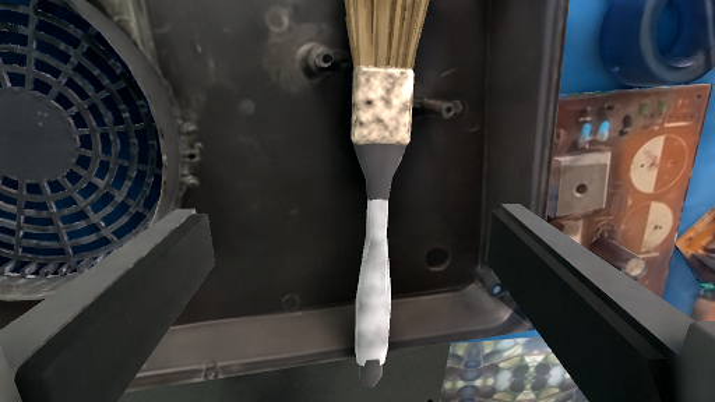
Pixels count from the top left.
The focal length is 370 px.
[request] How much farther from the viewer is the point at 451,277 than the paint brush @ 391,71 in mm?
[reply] Looks like 49 millimeters.
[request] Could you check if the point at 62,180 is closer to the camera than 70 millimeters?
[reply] No
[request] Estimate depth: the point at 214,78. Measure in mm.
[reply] 148 millimeters from the camera.
